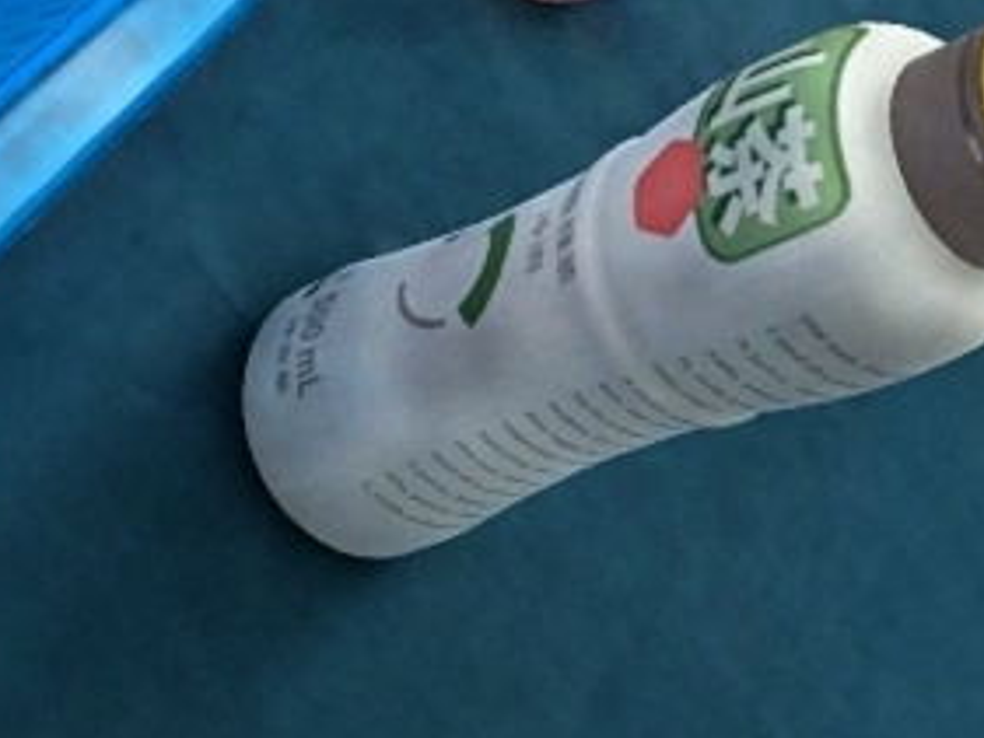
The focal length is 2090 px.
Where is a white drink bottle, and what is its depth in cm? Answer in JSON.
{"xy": [835, 274], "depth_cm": 36.3}
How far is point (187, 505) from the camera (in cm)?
45.4
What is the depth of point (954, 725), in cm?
61.2
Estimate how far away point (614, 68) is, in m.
0.610
